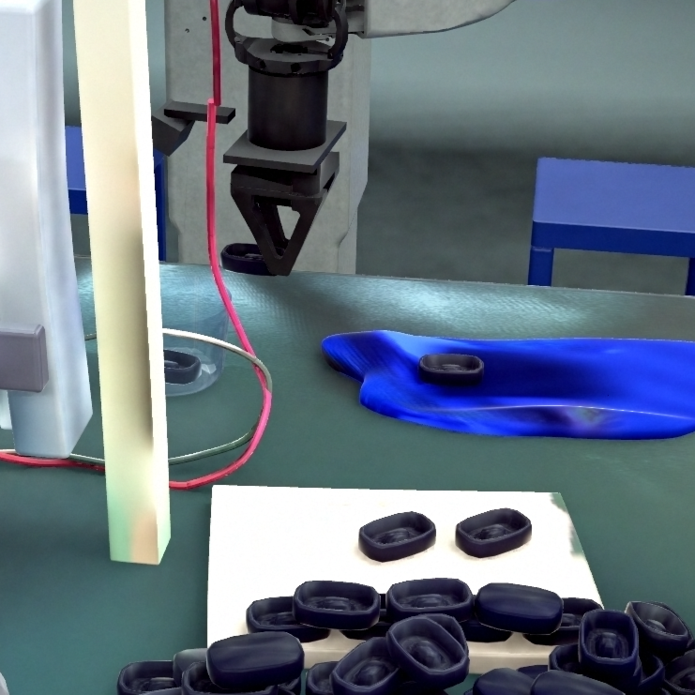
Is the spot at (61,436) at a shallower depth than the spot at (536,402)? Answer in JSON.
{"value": true}
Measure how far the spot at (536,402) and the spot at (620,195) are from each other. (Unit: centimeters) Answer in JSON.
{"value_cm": 135}
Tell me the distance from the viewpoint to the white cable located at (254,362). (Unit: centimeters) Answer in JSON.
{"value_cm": 115}
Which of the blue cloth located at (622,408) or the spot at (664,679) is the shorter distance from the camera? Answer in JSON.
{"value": "spot at (664,679)"}
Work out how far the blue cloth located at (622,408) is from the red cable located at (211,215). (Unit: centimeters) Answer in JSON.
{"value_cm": 36}
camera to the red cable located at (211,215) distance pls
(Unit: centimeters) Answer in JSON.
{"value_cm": 110}
